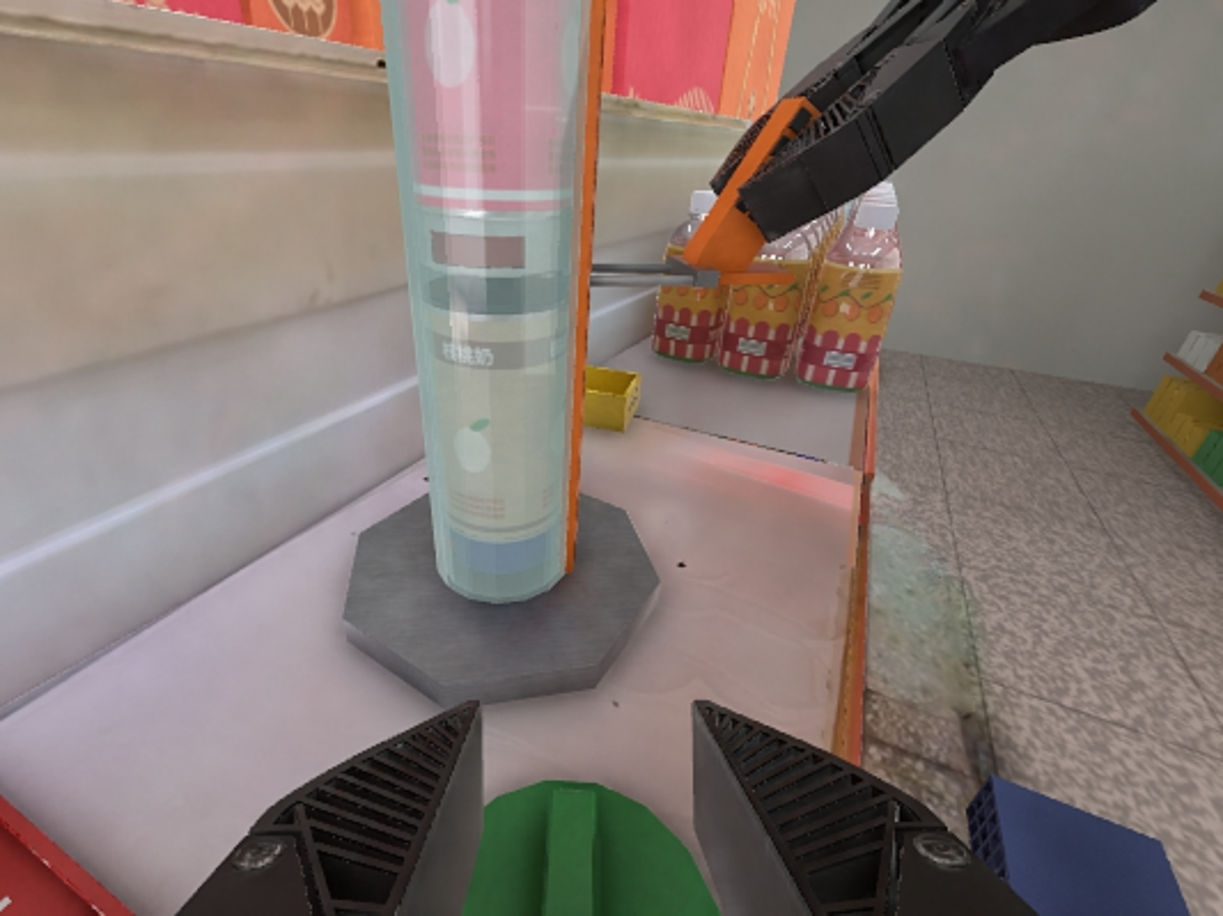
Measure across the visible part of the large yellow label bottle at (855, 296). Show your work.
Real size ~ 6.9 cm
Endpoints: (817, 286), (892, 306)
Size in the image = sqrt((892 - 817)**2 + (306 - 286)**2) = 78 px
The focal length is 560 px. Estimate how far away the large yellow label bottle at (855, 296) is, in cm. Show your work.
Depth = focal length * real size / size in the image = 560 * 6.9 / 78 = 49.5 cm
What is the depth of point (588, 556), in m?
0.302
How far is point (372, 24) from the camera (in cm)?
35.6
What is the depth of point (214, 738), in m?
0.221
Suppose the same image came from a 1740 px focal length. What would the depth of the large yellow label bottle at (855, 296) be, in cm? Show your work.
Depth = focal length * real size / size in the image = 1740 * 6.9 / 78 = 153.9 cm
